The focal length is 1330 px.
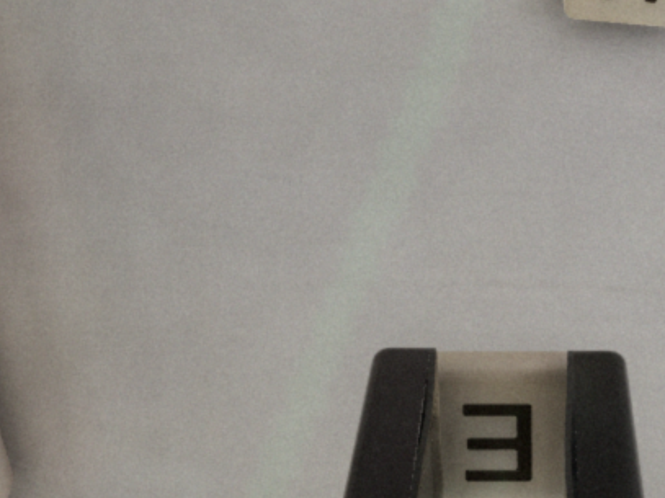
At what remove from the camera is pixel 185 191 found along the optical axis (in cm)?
23.0

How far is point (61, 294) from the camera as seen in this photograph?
9.55 inches

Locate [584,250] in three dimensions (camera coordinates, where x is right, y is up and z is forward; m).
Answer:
(0.043, 0.000, 0.225)

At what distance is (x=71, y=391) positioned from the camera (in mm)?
252

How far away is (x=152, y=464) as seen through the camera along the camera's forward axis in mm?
258

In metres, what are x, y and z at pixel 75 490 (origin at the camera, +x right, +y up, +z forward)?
(-0.047, -0.045, 0.263)

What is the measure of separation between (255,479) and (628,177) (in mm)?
92

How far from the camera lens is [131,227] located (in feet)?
0.769

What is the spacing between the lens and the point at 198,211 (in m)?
0.231

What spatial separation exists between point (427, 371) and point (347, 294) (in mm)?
87

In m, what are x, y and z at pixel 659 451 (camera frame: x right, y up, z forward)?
(0.060, -0.038, 0.243)

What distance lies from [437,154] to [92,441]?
8.7cm

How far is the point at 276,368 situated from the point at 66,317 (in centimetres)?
3.8

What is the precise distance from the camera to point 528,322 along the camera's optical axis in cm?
23.3

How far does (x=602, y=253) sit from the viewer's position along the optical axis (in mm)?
225

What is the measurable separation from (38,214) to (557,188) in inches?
3.46

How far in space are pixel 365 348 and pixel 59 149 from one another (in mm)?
62

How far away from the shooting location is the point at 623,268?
0.226 m
